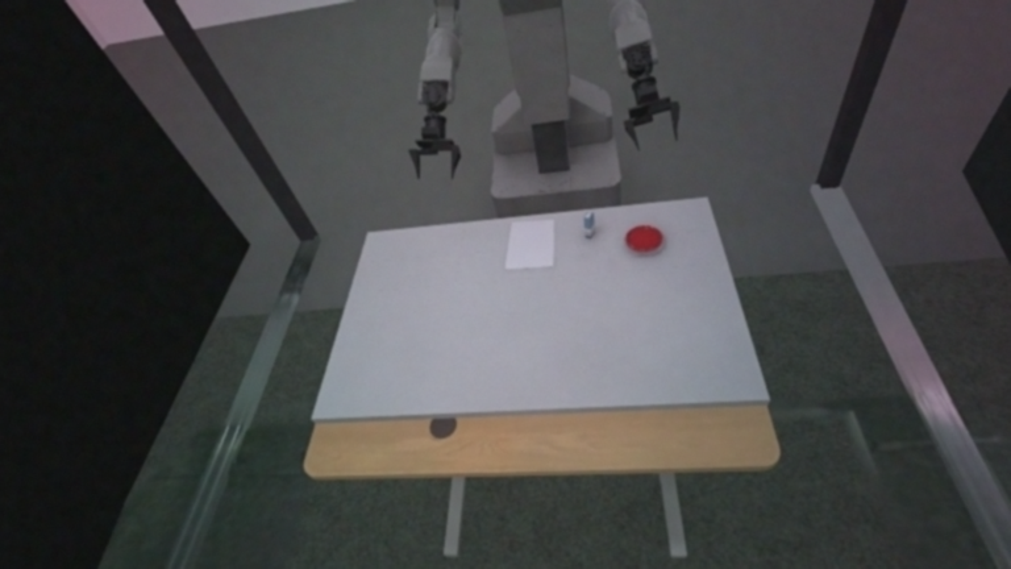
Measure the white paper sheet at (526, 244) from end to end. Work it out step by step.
True size ≈ 10.3 cm
Endpoints: (508, 244), (554, 244)
Apparent size = 554 − 508 = 46 px
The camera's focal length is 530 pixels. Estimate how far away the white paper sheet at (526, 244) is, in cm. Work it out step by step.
Distance from the camera = focal length × true size / apparent size = 530 × 10.3 / 46 = 118.7 cm
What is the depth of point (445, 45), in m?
1.574
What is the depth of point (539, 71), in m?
1.768
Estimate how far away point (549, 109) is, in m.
1.872
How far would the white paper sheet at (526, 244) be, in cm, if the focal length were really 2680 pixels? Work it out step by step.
Distance from the camera = focal length × true size / apparent size = 2680 × 10.3 / 46 = 600.1 cm
